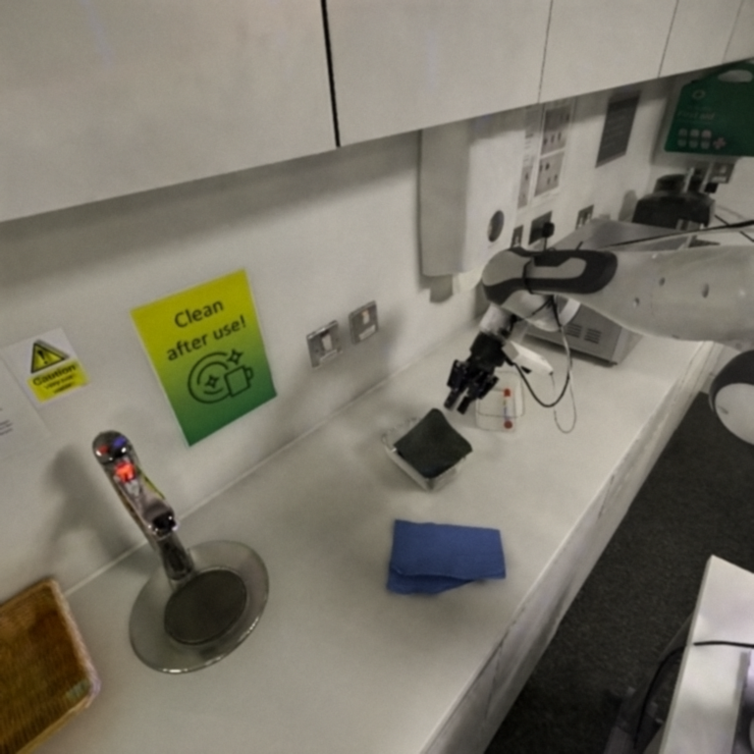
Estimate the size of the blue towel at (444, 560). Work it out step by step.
Actual span: about 19.3 cm
Edge pixels: (390, 556), (505, 566)
Apparent span = sqrt((505 - 390)^2 + (566 - 556)^2) = 115 px
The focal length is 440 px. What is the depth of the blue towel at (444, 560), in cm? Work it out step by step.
Depth = focal length * actual span / apparent span = 440 * 19.3 / 115 = 73.8 cm
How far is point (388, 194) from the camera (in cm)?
95.1
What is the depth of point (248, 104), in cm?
38.9
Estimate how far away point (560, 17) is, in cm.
68.4
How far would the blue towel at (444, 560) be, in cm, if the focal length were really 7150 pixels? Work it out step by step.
Depth = focal length * actual span / apparent span = 7150 * 19.3 / 115 = 1200.0 cm
